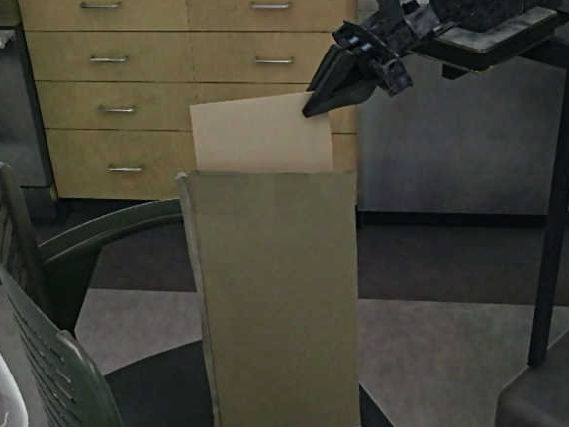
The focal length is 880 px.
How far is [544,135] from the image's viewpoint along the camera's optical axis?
7.992 ft

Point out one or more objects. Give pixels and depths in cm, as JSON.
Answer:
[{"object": "black seat", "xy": [160, 413], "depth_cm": 128.4}, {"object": "brown open-topped container", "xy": [249, 242], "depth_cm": 101.2}, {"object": "drawer", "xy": [276, 60], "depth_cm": 239.9}]

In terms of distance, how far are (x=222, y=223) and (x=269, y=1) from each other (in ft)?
4.835

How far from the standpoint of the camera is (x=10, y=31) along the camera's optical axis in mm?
2432

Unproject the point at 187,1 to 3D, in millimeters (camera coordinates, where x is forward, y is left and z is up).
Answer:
(2372, 262, 571)

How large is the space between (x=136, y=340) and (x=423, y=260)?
0.860 m

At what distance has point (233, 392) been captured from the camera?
110.9cm

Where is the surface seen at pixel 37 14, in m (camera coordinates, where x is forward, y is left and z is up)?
(2.446, 0.686, 0.552)

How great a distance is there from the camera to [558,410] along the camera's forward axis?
175.0 centimetres

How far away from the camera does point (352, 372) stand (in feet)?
3.803

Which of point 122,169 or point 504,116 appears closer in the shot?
point 504,116

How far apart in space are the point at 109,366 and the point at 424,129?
3.502ft

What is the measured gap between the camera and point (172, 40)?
2.436 meters

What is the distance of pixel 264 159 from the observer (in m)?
1.017

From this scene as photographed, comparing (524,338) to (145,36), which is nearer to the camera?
(524,338)

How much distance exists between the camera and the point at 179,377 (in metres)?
1.334

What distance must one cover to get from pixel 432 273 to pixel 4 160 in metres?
1.320

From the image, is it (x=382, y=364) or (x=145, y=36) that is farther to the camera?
(x=145, y=36)
